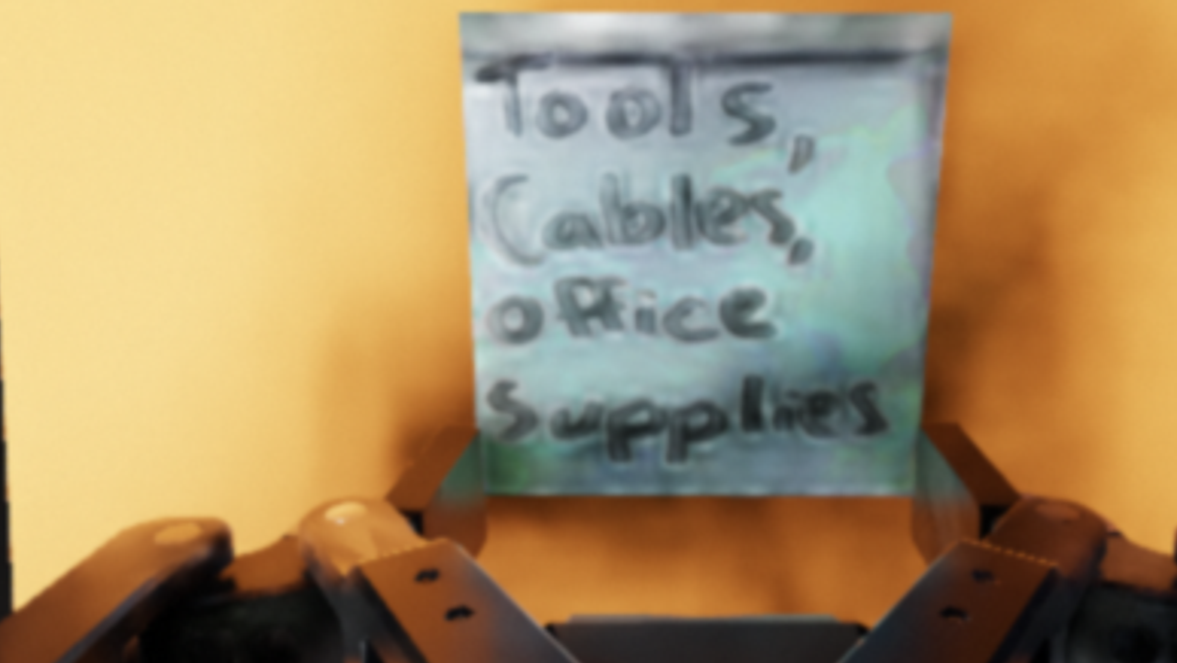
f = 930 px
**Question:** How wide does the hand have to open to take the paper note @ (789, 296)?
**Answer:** 76 mm

